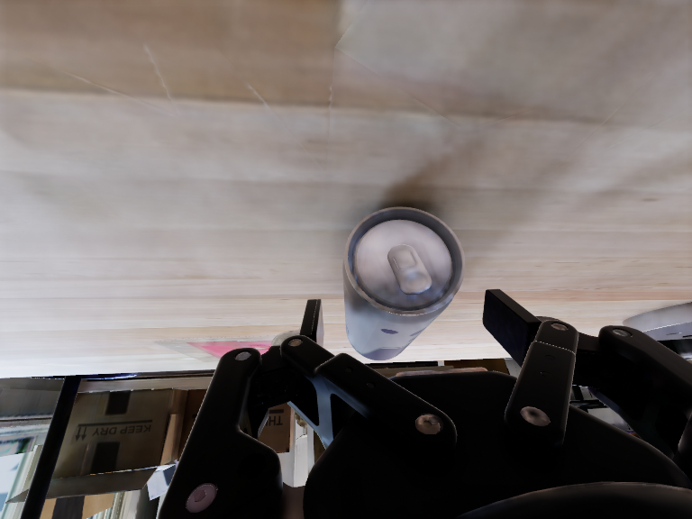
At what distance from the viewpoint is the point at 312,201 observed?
133 millimetres

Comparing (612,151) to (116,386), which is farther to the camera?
(116,386)

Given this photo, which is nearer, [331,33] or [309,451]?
[331,33]

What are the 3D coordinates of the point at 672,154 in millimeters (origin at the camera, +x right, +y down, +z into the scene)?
(129, -41, 117)

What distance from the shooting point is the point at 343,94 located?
8.7cm

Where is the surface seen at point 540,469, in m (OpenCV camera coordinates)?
(0.042, 0.046, 0.064)

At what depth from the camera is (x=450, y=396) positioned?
3.36 inches

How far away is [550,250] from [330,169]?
0.160 metres

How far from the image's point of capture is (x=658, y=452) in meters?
0.067

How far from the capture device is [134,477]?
0.990 m

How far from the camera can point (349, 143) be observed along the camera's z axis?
0.104 metres

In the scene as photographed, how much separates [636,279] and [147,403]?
141.9 centimetres

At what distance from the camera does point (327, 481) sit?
0.064 m

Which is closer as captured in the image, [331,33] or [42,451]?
[331,33]

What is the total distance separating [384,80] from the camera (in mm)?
84

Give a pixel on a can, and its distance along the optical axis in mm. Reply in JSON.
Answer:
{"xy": [401, 288], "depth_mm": 121}

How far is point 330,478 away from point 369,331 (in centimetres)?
8.9

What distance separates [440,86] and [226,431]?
4.35 inches
